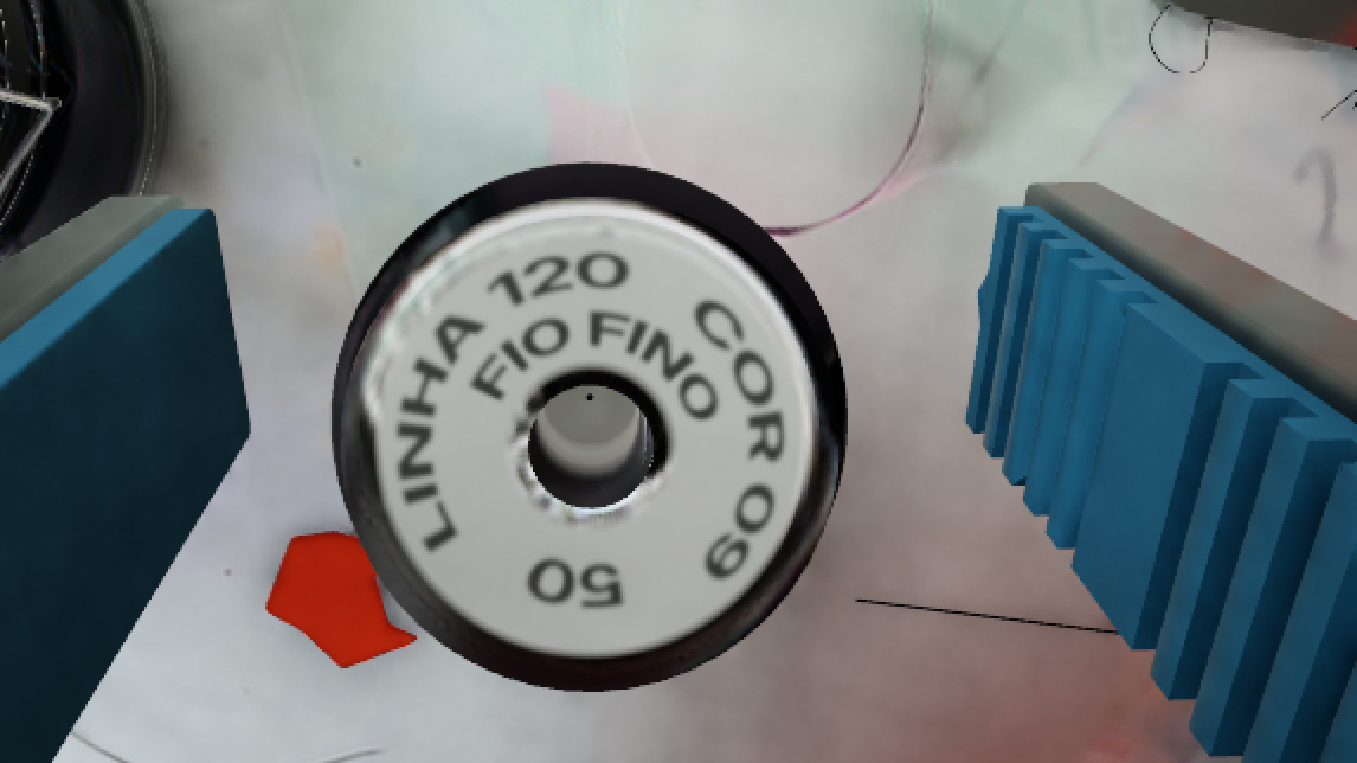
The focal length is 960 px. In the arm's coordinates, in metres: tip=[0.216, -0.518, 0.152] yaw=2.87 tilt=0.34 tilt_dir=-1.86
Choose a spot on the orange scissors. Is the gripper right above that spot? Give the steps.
Orange scissors: pixel (1298, 3)
Spot straight below the gripper: (592, 278)
Offset right in the image ≈ 0.126 m
Offset up in the image ≈ 0.048 m
Image right, in the arm's axes = (cos(yaw), sin(yaw)) = (cos(2.87), sin(2.87)) = (-0.963, 0.268)
Image up, in the arm's axes = (-sin(yaw), cos(yaw)) = (-0.268, -0.963)
Move = offset right × image right + offset up × image up = 0.126 × (-0.963, 0.268) + 0.048 × (-0.268, -0.963) = (-0.134, -0.012) m
New position = tip + move = (0.216, -0.518) + (-0.134, -0.012) = (0.082, -0.530) m
Length of the move = √((-0.134)² + (-0.012)²) = 0.135 m
Lined up (within 0.02 m)? 0.135 ≥ 0.02, so no
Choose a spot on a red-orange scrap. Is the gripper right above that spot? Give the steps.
Red-orange scrap: pixel (316, 593)
Spot straight below the gripper: (592, 278)
Offset right in the image ≈ -0.050 m
Offset up in the image ≈ -0.055 m
Image right, in the arm's axes = (cos(yaw), sin(yaw)) = (cos(2.87), sin(2.87)) = (-0.963, 0.268)
Image up, in the arm's axes = (-sin(yaw), cos(yaw)) = (-0.268, -0.963)
Move = offset right × image right + offset up × image up = -0.050 × (-0.963, 0.268) + (-0.055) × (-0.268, -0.963) = (0.063, 0.040) m
New position = tip + move = (0.216, -0.518) + (0.063, 0.040) = (0.279, -0.478) m
Length of the move = √(0.063² + 0.040²) = 0.075 m
Lined up (within 0.02 m)? 0.075 ≥ 0.02, so no
